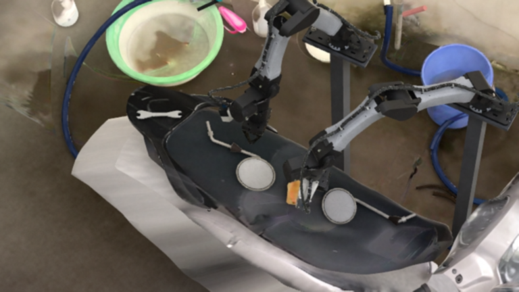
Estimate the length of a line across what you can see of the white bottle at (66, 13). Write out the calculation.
Physical size: about 10.3 cm
Edge pixels: (52, 13), (78, 13)
Apparent size = 78 - 52 = 26 px
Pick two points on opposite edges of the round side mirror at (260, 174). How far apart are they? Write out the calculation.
Physical size: about 11.9 cm
Edge pixels: (237, 166), (274, 180)
Apparent size = sqrt((274 - 237)^2 + (180 - 166)^2) = 40 px
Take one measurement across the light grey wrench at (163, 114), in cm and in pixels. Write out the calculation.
Physical size: about 11.3 cm
Edge pixels: (140, 114), (177, 114)
Apparent size = 177 - 140 = 37 px
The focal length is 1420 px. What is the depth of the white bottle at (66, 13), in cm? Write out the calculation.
Distance from the camera = focal length * physical size / apparent size = 1420 * 10.3 / 26 = 562.5 cm
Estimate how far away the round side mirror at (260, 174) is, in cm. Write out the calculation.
Distance from the camera = focal length * physical size / apparent size = 1420 * 11.9 / 40 = 422.4 cm
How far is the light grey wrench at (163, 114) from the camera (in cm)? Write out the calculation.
Distance from the camera = focal length * physical size / apparent size = 1420 * 11.3 / 37 = 433.7 cm
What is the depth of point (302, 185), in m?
3.861
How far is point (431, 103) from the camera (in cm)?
390.9
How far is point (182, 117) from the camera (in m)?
4.298
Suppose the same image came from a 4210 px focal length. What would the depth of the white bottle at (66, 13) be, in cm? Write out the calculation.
Distance from the camera = focal length * physical size / apparent size = 4210 * 10.3 / 26 = 1667.8 cm
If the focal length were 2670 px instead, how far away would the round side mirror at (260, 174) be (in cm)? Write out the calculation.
Distance from the camera = focal length * physical size / apparent size = 2670 * 11.9 / 40 = 794.3 cm
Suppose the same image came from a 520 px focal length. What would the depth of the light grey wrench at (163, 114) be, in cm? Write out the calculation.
Distance from the camera = focal length * physical size / apparent size = 520 * 11.3 / 37 = 158.8 cm
